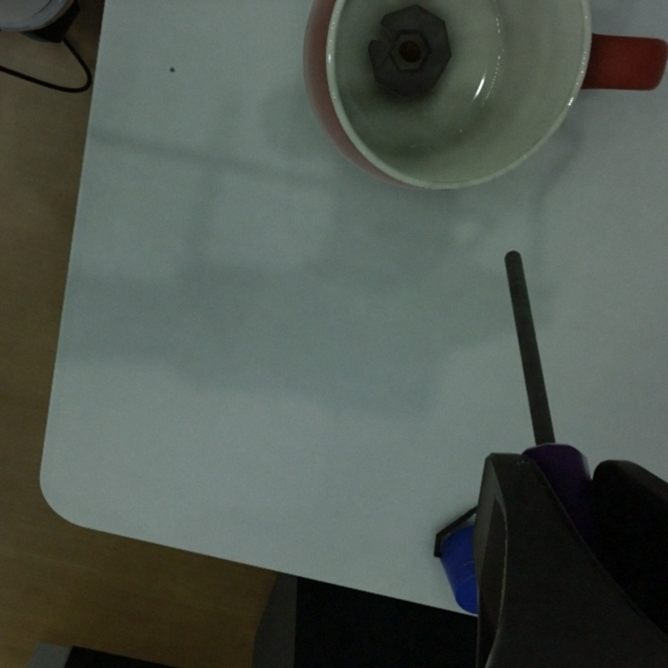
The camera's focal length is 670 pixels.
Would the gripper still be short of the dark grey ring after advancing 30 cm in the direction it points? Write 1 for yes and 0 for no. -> 0
